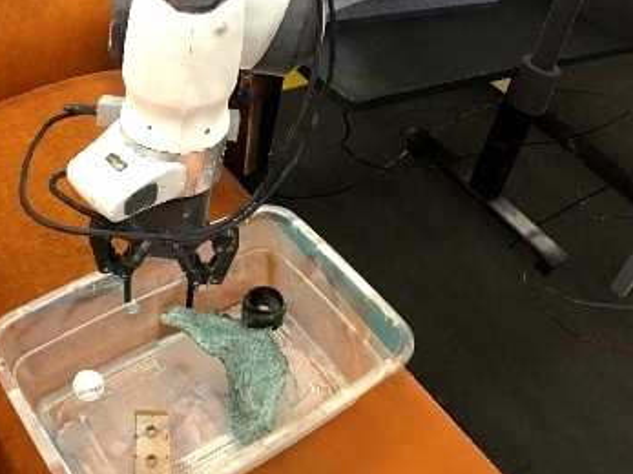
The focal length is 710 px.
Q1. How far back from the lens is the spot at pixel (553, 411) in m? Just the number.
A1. 1.46

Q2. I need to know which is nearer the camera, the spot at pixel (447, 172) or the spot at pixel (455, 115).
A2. spot at pixel (447, 172)

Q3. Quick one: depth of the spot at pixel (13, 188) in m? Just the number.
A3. 1.03

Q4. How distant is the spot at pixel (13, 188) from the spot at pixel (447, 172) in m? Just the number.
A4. 1.22

